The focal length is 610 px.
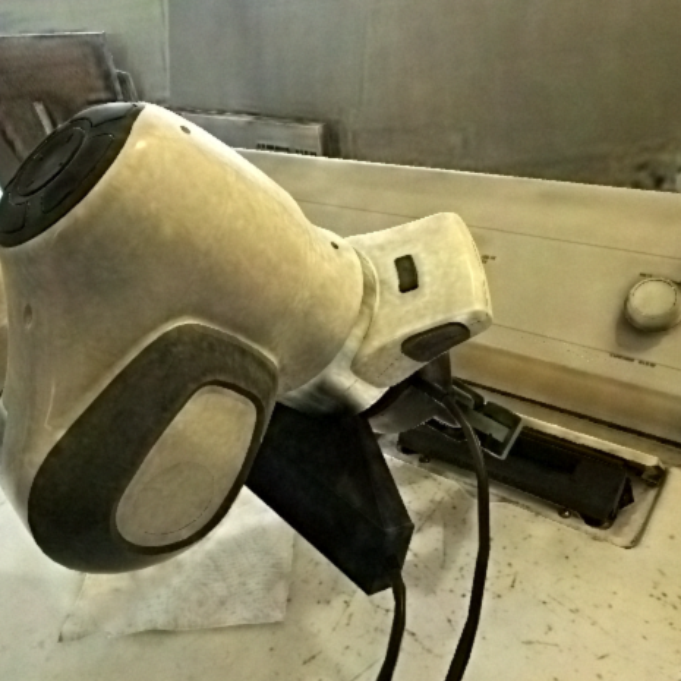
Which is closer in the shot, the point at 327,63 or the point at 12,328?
the point at 12,328

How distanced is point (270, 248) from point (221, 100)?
1.030 meters

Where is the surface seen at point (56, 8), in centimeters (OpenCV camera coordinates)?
(-59.6, -69.6, 132.1)

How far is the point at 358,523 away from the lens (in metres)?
0.289

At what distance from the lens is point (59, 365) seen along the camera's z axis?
0.213 m

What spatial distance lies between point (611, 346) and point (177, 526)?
1.239 ft

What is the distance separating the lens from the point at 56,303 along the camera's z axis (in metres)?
0.208

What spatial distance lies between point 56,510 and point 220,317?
89 mm

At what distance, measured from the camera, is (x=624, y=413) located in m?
0.496

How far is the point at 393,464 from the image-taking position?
1.644ft

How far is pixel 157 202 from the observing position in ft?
0.674

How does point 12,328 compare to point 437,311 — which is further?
point 437,311

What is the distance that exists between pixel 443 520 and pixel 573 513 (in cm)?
9.6

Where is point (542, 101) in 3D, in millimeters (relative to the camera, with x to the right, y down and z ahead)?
(266, -312, 815)

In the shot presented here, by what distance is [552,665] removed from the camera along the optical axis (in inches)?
13.55

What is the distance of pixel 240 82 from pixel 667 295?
34.91 inches

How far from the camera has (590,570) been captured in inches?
15.52

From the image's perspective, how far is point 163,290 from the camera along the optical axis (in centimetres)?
21.6

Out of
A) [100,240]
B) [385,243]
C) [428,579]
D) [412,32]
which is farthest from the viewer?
[412,32]

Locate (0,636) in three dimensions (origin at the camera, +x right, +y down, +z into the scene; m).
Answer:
(-0.227, 0.198, 0.403)

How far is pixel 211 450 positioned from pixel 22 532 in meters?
0.340

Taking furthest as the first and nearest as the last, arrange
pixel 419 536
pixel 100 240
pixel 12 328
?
pixel 419 536, pixel 12 328, pixel 100 240

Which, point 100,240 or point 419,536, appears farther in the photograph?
point 419,536
